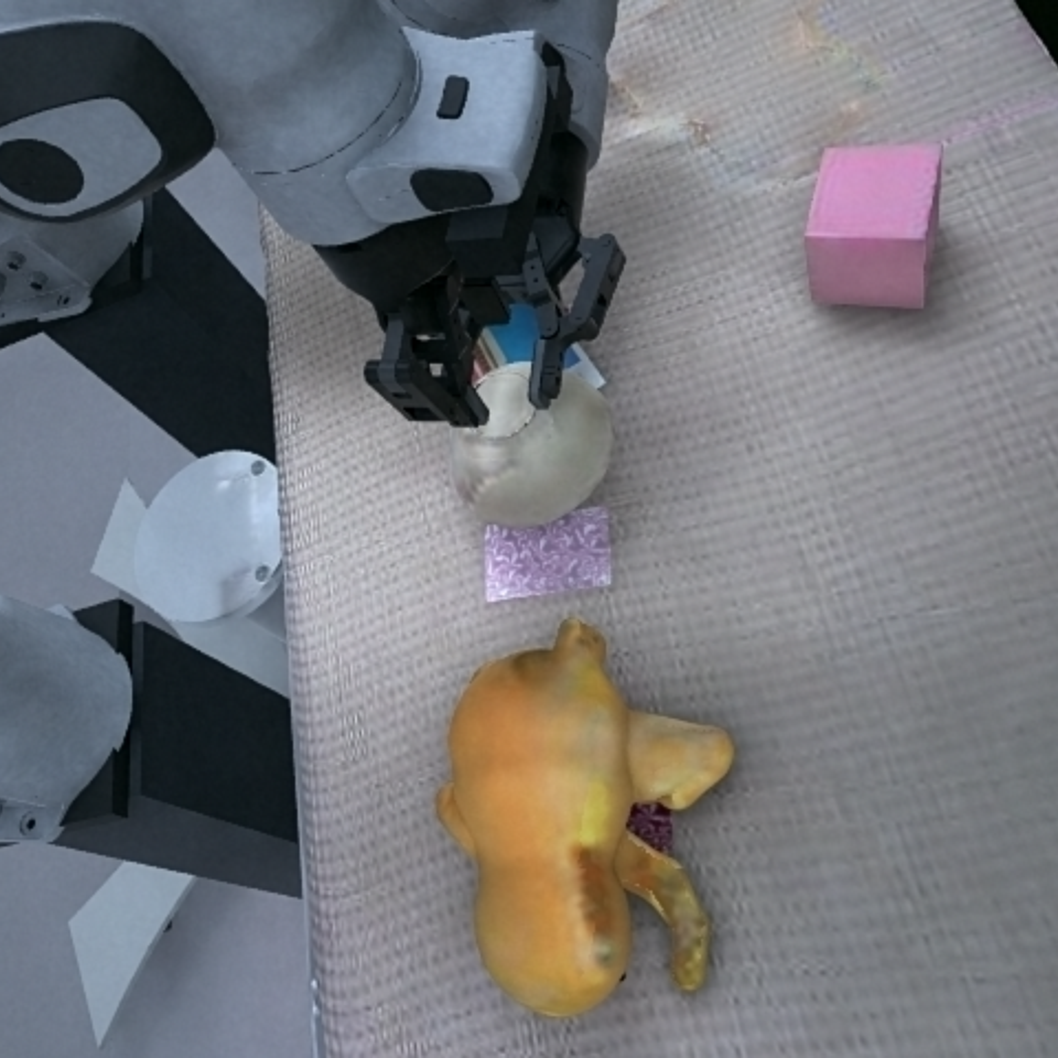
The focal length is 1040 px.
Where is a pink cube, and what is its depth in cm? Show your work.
Position in the image: (854, 206)
Edges: (867, 306), (876, 145)
Size in pixels = √((876 − 867)² + (306 − 145)²) = 161 px
Actual size ≈ 10.0 cm
Distance = focal length × actual size ÷ size in pixels = 1040 × 10.0 ÷ 161 = 64.6 cm
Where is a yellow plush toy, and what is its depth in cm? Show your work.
Position in the image: (552, 838)
Edges: (554, 1015), (603, 637)
Size in pixels = √((603 − 554)² + (1015 − 637)²) = 381 px
Actual size ≈ 20.2 cm
Distance = focal length × actual size ÷ size in pixels = 1040 × 20.2 ÷ 381 = 55.1 cm
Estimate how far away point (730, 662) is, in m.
0.634
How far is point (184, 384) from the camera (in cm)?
115.2
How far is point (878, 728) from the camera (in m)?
0.587
